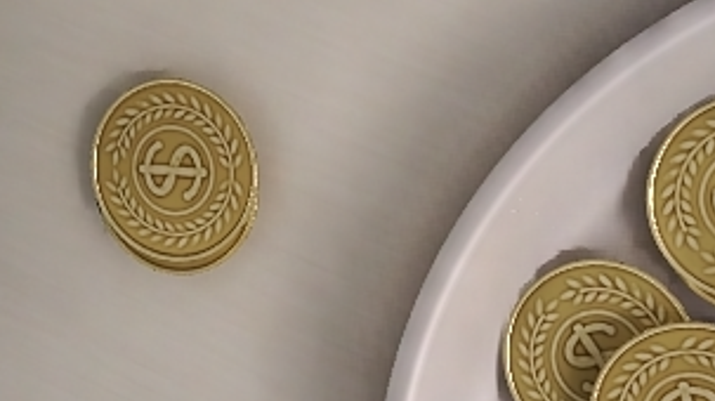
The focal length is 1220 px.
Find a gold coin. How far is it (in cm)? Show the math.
Location: (182, 163)
Endpoints: (133, 87), (215, 252)
Apparent span = sqrt((215 - 133)^2 + (252 - 87)^2) = 184 px
Physical span: about 3.4 cm
Distance from the camera = focal length * physical span / apparent span = 1220 * 3.4 / 184 = 22.5 cm
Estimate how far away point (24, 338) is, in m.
0.25
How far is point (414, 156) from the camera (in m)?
0.22
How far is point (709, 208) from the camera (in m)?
0.20
